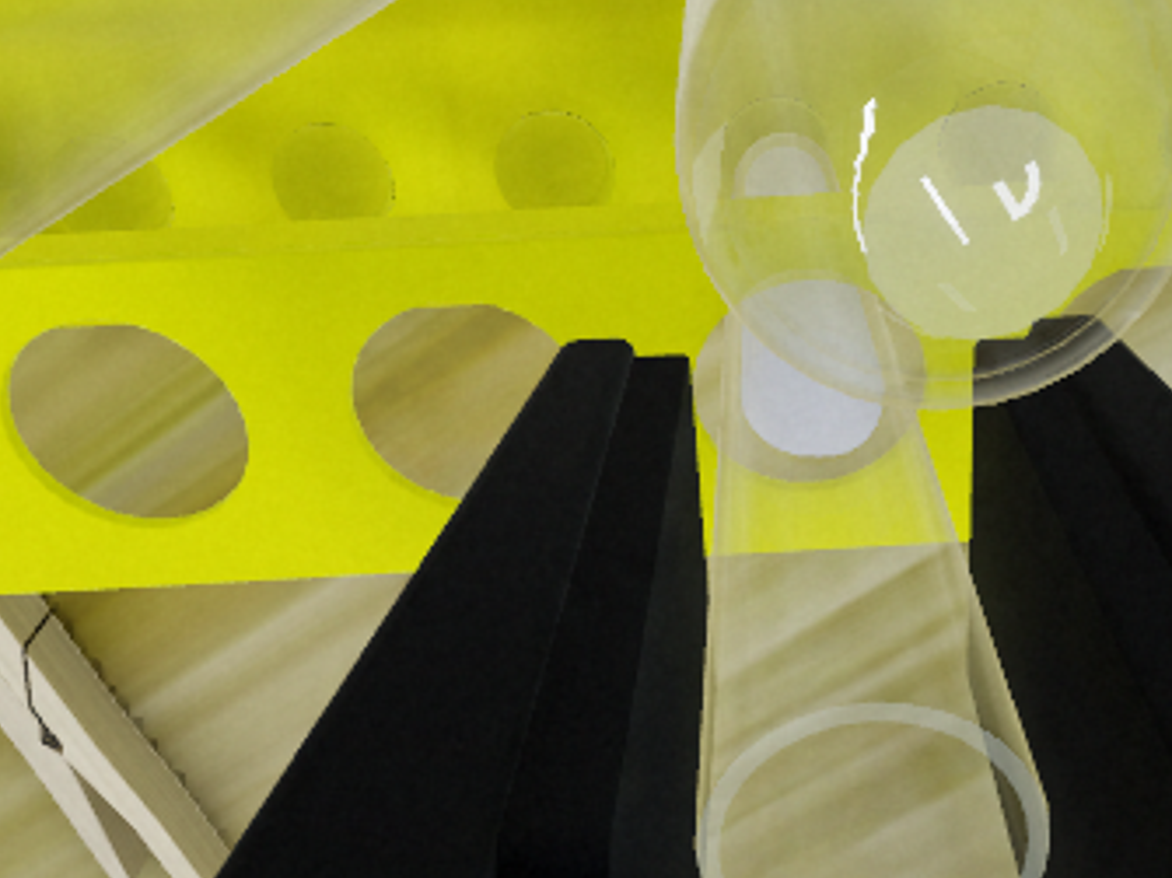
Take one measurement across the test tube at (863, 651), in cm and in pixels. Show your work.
Real size ~ 1.4 cm
Edges: (707, 642), (996, 659)
Apparent size = sqrt((996 - 707)**2 + (659 - 642)**2) = 289 px
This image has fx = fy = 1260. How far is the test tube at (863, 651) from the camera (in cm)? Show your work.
Depth = focal length * real size / apparent size = 1260 * 1.4 / 289 = 6.1 cm
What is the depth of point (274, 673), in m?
0.25
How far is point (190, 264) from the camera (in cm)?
10.9
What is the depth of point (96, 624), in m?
0.24
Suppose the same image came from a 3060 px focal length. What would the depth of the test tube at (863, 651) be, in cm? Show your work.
Depth = focal length * real size / apparent size = 3060 * 1.4 / 289 = 14.8 cm
